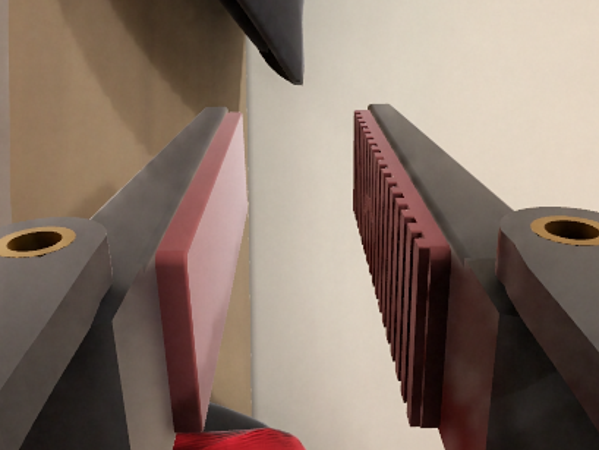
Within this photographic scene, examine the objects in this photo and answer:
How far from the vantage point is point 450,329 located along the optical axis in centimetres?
6.0

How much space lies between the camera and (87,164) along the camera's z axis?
0.15 meters

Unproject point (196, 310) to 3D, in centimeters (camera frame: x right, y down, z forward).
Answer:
(-1.1, 0.9, 6.4)

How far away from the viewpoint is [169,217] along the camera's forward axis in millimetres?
66

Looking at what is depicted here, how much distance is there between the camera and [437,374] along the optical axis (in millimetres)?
64

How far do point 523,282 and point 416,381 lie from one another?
2.6cm

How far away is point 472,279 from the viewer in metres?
0.05

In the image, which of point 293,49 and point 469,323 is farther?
point 293,49

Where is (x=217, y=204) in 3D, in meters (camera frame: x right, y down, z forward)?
(-0.011, -0.003, 0.082)

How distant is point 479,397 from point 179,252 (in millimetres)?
30

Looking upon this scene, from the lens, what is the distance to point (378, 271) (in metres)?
0.09

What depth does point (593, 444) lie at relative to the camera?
49mm

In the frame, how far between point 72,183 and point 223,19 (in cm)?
12.6

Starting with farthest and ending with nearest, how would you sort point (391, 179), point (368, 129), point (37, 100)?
1. point (37, 100)
2. point (368, 129)
3. point (391, 179)

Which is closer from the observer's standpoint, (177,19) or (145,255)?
(145,255)

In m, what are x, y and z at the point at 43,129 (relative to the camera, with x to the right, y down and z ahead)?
(-0.057, -0.021, 0.138)

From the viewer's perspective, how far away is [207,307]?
0.07 meters

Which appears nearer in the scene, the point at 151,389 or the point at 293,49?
the point at 151,389

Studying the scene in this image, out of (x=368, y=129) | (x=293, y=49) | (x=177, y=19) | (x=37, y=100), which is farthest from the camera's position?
(x=177, y=19)

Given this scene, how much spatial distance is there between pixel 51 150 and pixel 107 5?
0.05 metres

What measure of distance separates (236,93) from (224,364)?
4.29 inches

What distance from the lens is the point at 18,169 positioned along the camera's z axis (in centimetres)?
12.9

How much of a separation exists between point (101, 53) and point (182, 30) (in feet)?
0.18
